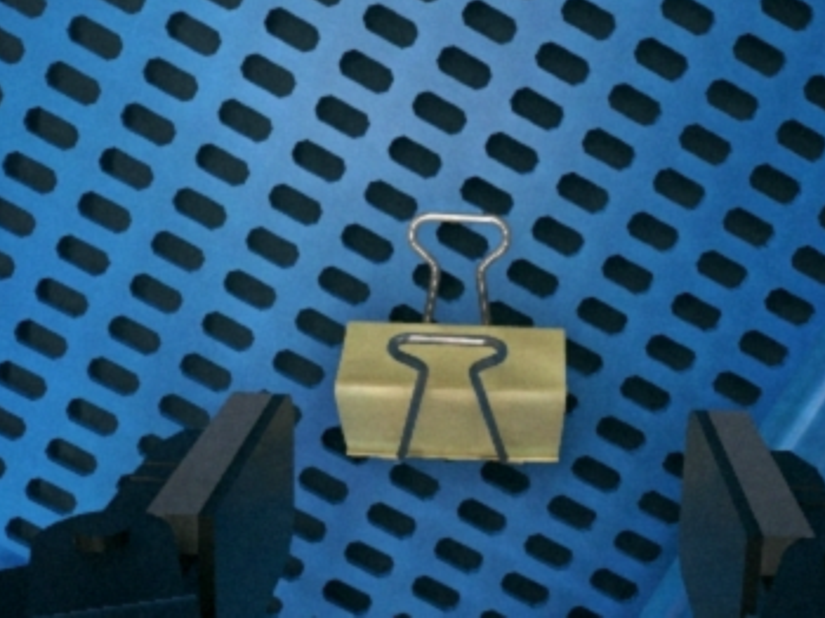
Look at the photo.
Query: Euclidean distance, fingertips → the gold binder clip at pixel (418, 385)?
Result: The gap from the gripper tips to the gold binder clip at pixel (418, 385) is around 0.7 in.
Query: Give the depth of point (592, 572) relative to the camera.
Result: The estimated depth of point (592, 572) from the camera is 7.5 in.
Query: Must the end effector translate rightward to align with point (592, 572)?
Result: yes
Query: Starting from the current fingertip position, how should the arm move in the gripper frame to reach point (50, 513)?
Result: The move that takes the tool tip to point (50, 513), in its own frame, is 2.7 in left, 0.8 in down and 1.4 in forward.
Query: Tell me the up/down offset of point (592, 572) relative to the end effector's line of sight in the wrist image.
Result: Seen from the wrist camera, point (592, 572) sits off the gripper axis vertically, at 1.2 in down.
